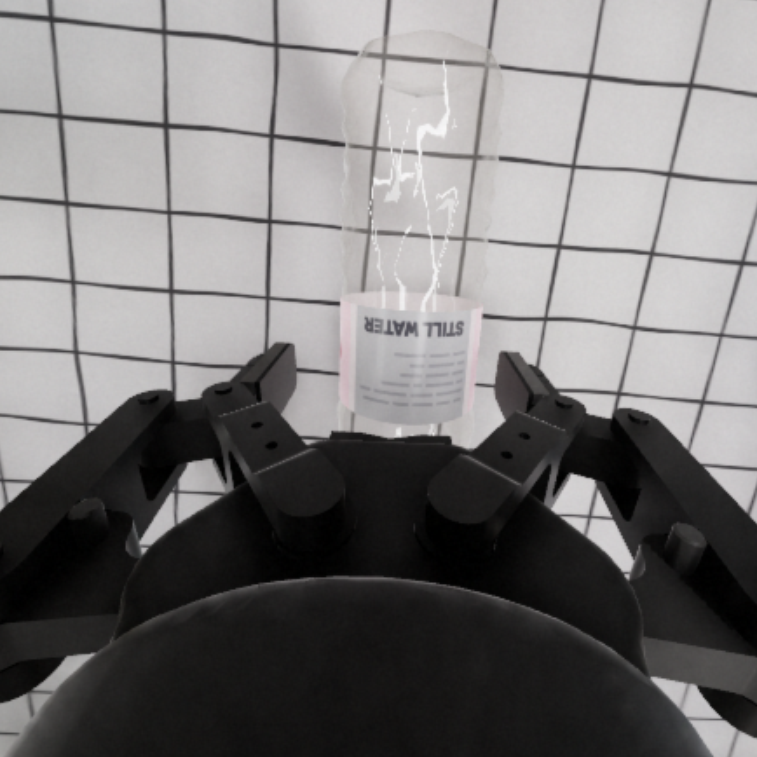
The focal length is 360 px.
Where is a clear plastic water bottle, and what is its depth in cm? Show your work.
Pixel: (416, 318)
Endpoints: (340, 233), (488, 240)
Apparent size = √((488 − 340)² + (240 − 233)²) = 148 px
Physical size ≈ 5.5 cm
Distance = focal length × physical size / apparent size = 360 × 5.5 / 148 = 13.4 cm
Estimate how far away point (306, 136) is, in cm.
16.5
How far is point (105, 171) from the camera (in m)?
0.17
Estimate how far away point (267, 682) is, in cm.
2.3
